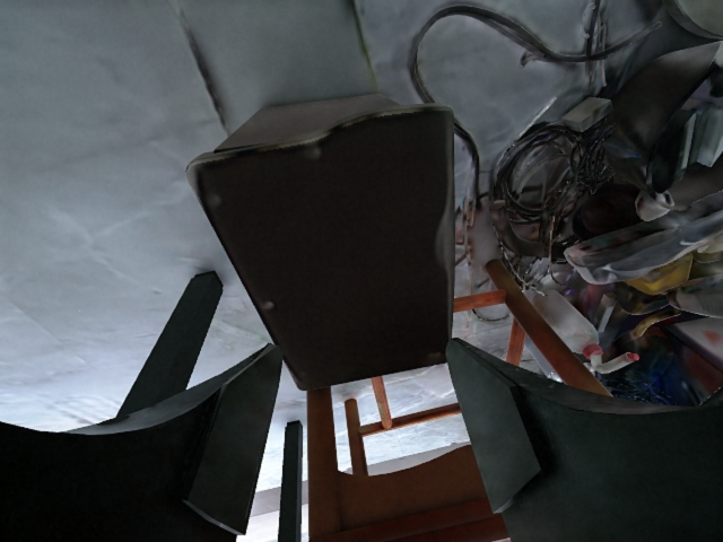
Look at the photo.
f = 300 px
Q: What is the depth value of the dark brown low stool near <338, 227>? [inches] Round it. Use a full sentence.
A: From the lens, the dark brown low stool near <338, 227> is about 10 in away.
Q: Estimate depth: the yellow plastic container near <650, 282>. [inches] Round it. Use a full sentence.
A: Along the camera's viewing axis, the yellow plastic container near <650, 282> is 22 in out.
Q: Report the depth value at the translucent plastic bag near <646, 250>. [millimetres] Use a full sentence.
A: Looking through the camera, the translucent plastic bag near <646, 250> is about 499 mm away.
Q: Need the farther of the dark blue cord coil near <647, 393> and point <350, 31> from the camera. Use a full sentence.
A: Of the pair the dark blue cord coil near <647, 393> and point <350, 31>, the one farther out is the dark blue cord coil near <647, 393>.
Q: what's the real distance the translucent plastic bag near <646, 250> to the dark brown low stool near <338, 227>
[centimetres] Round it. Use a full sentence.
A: A string stretched from the translucent plastic bag near <646, 250> to the dark brown low stool near <338, 227> would measure 55 cm.
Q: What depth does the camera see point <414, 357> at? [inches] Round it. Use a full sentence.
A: In camera coordinates, point <414, 357> has a depth of 15 in.
